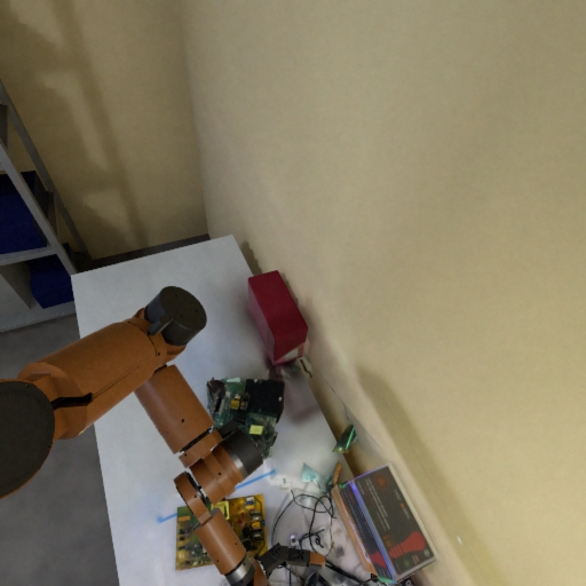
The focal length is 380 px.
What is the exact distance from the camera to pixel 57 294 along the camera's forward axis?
1.874 meters

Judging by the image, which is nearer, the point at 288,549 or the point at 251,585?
the point at 251,585

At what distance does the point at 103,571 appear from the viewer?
1.404 meters

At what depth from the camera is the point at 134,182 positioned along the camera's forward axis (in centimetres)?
197.7

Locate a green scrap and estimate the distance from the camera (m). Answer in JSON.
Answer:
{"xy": [345, 446], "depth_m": 0.951}

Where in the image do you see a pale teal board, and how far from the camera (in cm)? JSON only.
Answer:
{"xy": [314, 475], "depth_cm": 95.1}

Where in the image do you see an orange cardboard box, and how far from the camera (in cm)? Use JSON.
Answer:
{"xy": [357, 548], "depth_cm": 84.7}

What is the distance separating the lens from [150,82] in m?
1.646

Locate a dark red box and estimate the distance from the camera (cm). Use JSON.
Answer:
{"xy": [280, 327], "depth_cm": 101.5}

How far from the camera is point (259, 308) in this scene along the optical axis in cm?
107.2

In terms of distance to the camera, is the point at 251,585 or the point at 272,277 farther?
the point at 272,277

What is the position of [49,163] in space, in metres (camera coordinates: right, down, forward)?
(-1.109, -0.592, 1.735)

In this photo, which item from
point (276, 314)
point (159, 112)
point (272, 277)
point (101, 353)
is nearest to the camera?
point (101, 353)

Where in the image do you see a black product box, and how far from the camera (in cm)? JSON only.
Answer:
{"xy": [355, 513], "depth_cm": 79.0}

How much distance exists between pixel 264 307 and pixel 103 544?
119.3 cm

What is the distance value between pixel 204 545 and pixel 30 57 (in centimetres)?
172.9

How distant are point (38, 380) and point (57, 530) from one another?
4.723ft

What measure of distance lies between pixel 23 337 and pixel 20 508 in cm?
81.4

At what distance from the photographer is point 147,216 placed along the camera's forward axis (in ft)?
7.131

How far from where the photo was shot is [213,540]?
2.020 ft

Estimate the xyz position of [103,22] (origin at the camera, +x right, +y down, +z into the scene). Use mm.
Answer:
(-708, -1012, 1423)

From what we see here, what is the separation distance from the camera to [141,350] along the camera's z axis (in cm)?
56.5
